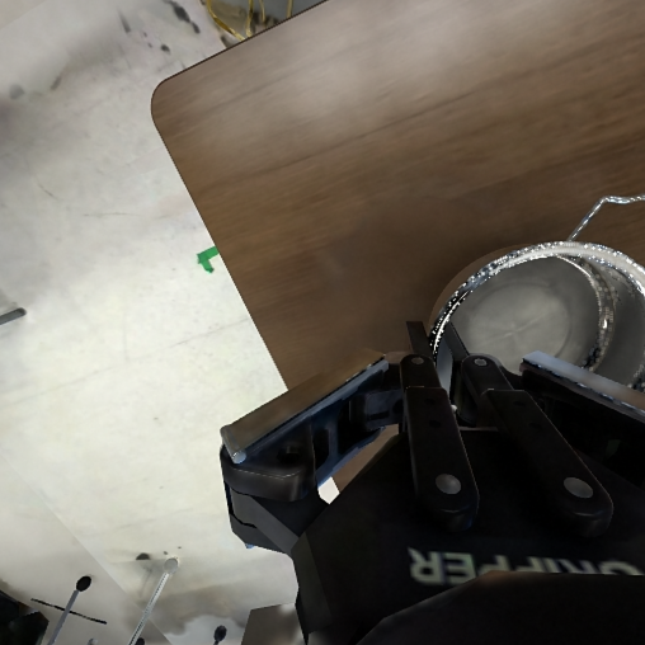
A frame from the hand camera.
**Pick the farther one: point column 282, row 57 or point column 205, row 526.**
point column 205, row 526

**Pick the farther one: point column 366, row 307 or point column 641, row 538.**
point column 366, row 307

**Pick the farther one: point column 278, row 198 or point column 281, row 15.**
point column 281, row 15

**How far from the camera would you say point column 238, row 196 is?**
20.1 cm

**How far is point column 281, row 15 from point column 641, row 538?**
98.6 cm

